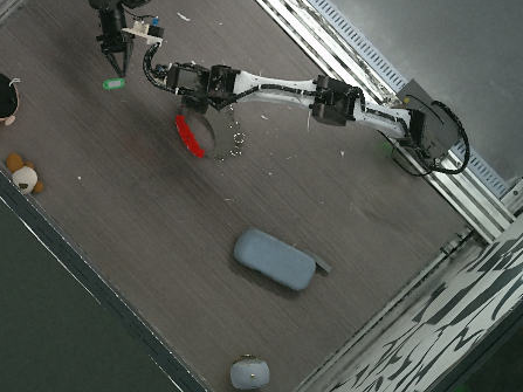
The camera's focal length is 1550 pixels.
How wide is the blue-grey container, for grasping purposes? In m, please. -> 0.09 meters or so.
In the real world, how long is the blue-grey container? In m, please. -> Roughly 0.19 meters at its longest.
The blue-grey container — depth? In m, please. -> 3.62 meters from the camera.
